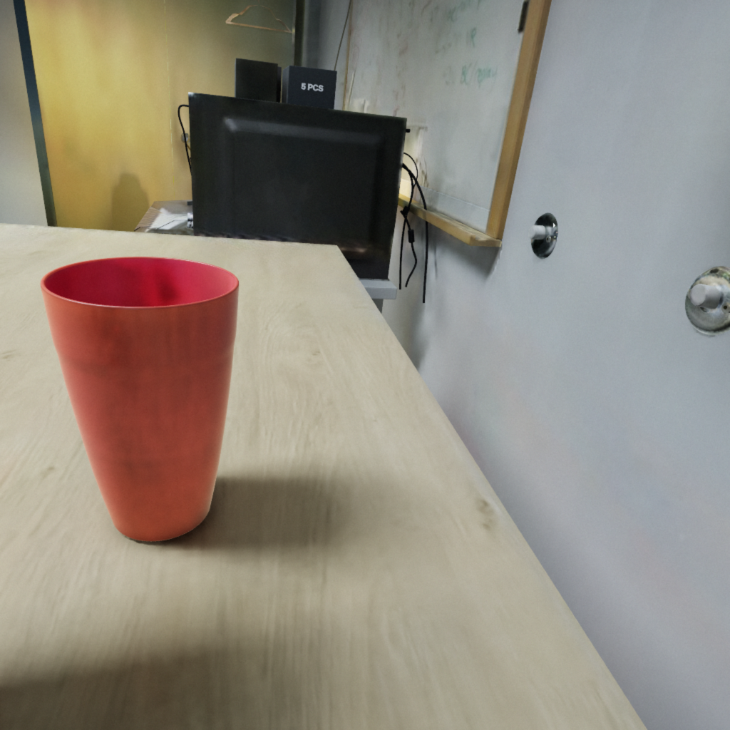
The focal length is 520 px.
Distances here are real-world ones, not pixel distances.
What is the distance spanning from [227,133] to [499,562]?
111.8cm

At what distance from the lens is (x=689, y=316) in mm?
607

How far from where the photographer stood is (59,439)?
33.5 centimetres

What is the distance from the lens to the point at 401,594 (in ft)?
0.82

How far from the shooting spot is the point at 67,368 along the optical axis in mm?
217

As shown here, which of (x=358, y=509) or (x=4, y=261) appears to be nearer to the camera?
(x=358, y=509)

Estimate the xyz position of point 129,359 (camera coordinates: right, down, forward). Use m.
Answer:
(-0.094, -0.002, 0.206)

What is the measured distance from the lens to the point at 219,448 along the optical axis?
266mm

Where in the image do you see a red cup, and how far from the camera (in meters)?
(135,432), 0.223 meters

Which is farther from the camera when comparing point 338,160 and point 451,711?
point 338,160

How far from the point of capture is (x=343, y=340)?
1.784ft

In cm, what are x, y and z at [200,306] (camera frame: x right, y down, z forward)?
(-6.7, -2.4, 21.1)

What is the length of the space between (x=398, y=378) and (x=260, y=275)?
350 mm

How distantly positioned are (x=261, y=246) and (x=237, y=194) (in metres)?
0.34

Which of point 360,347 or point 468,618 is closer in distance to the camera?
point 468,618

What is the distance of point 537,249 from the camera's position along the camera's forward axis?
913 millimetres

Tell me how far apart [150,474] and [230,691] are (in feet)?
0.32

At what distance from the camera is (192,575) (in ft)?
0.81
